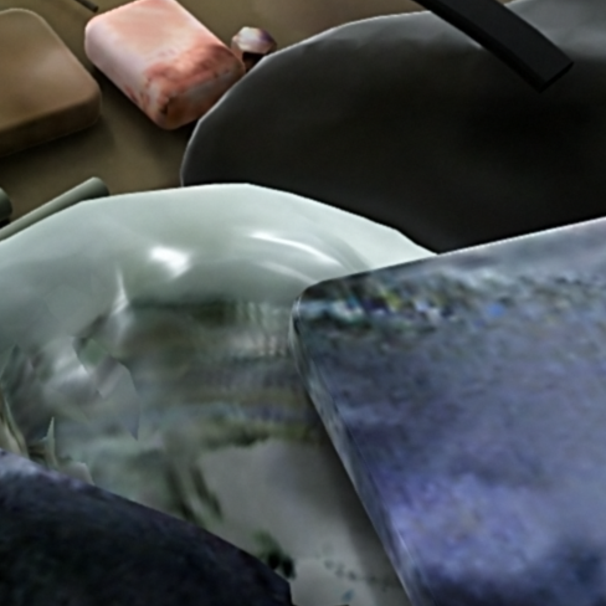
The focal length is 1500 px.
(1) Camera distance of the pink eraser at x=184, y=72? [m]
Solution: 0.495
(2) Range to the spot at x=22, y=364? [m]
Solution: 0.340
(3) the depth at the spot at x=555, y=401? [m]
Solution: 0.294
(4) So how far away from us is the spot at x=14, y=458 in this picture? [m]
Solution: 0.260
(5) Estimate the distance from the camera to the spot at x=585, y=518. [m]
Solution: 0.276
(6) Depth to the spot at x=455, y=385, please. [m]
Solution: 0.295
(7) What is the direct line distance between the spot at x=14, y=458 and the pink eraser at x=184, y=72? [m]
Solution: 0.256
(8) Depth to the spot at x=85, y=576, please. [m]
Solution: 0.243
